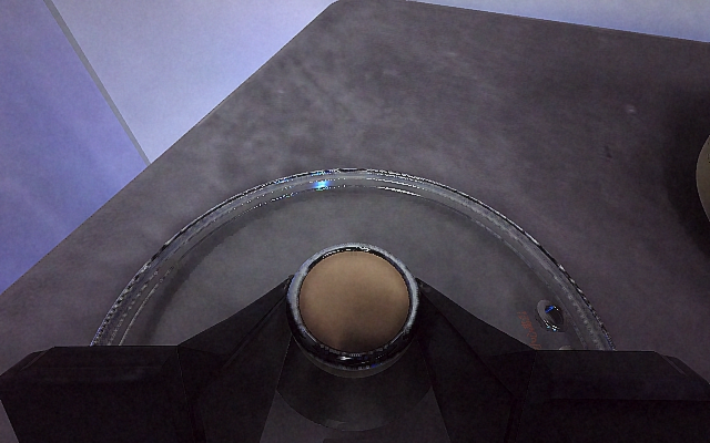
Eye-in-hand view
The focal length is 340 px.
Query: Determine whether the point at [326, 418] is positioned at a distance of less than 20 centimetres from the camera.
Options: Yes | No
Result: Yes
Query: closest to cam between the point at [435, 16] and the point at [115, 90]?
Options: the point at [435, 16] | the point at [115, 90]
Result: the point at [435, 16]
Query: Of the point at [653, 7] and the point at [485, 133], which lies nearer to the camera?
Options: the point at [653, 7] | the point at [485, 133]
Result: the point at [485, 133]
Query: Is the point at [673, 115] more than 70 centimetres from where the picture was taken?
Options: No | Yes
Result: No
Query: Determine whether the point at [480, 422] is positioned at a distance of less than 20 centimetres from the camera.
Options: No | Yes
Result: Yes
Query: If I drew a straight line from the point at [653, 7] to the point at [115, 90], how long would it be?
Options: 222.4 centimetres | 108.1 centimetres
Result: 108.1 centimetres
